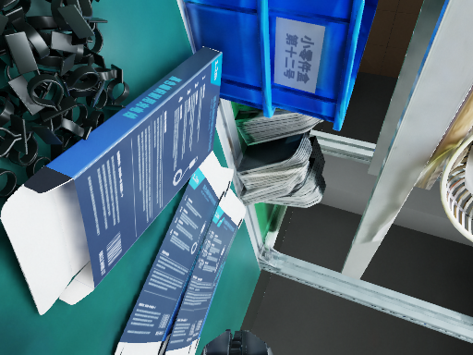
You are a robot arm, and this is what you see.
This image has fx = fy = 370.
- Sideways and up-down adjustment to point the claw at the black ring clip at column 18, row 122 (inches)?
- 3in left, then 3in up.
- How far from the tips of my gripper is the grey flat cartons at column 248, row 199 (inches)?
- 15in.
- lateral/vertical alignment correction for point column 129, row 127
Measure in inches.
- 2in left, then 3in up.
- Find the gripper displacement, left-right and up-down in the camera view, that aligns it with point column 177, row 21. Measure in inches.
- 2in left, then 5in up.
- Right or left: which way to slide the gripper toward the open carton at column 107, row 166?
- Left.
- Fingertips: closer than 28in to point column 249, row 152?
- Yes.
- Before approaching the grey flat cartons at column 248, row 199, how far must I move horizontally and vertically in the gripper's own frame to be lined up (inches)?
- 1in right, then 2in down.
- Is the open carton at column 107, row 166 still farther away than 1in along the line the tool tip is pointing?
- Yes.
